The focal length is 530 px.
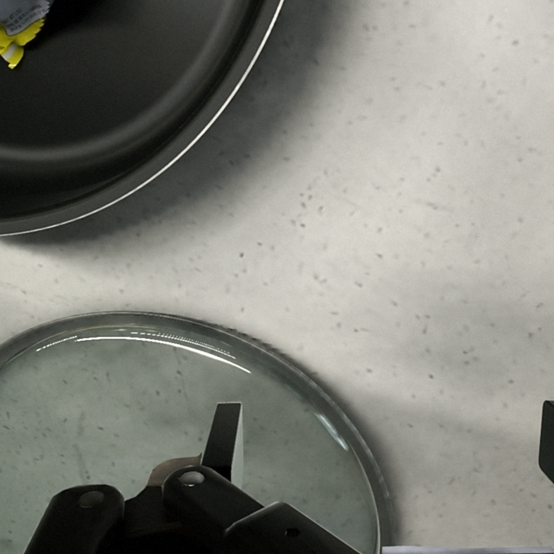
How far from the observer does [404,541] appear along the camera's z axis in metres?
0.305

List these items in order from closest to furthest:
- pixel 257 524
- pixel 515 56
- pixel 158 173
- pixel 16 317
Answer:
pixel 257 524 → pixel 158 173 → pixel 515 56 → pixel 16 317

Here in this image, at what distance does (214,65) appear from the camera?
0.236 meters

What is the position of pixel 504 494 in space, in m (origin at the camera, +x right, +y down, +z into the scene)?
(0.124, 0.119, 0.288)

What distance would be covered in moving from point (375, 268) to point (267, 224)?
0.058 m

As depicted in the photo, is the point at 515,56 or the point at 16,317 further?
the point at 16,317

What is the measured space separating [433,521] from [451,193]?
18.5 cm

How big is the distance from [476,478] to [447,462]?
19 mm

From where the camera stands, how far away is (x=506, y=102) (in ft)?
0.758

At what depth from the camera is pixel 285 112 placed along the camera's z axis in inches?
9.57

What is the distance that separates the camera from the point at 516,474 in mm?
284

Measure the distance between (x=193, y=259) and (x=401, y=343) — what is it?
114 millimetres

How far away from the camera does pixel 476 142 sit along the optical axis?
0.237 m

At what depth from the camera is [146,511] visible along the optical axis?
0.343 feet

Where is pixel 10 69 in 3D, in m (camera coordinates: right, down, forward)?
(-0.126, -0.098, 0.249)

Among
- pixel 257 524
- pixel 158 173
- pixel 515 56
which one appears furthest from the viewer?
pixel 515 56

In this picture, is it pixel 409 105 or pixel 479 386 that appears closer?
pixel 409 105

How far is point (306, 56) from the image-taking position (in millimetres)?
235

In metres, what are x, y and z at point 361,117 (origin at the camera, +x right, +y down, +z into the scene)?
(0.038, -0.072, 0.240)

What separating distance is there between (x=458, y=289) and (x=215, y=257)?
121 mm

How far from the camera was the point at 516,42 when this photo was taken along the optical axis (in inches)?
8.82

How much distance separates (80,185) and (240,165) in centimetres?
7.5

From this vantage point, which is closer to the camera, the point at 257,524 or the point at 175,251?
the point at 257,524
